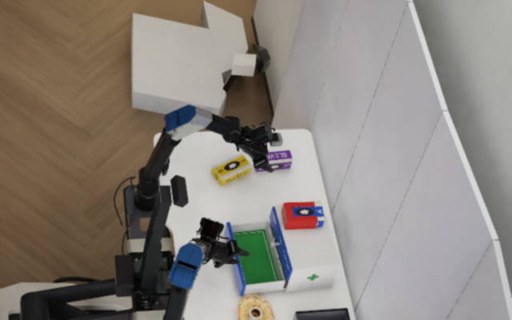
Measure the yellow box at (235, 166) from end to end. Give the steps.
True span ~ 13.5 cm
Edge pixels: (214, 177), (248, 161)
Apparent span = sqrt((248 - 214)**2 + (177 - 161)**2) = 38 px
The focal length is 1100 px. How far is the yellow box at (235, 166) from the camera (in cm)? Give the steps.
Depth = focal length * true span / apparent span = 1100 * 13.5 / 38 = 390.8 cm
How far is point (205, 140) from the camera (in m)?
4.038
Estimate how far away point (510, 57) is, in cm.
268.7
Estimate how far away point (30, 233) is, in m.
4.567
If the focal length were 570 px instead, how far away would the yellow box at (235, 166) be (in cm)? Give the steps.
Depth = focal length * true span / apparent span = 570 * 13.5 / 38 = 202.5 cm
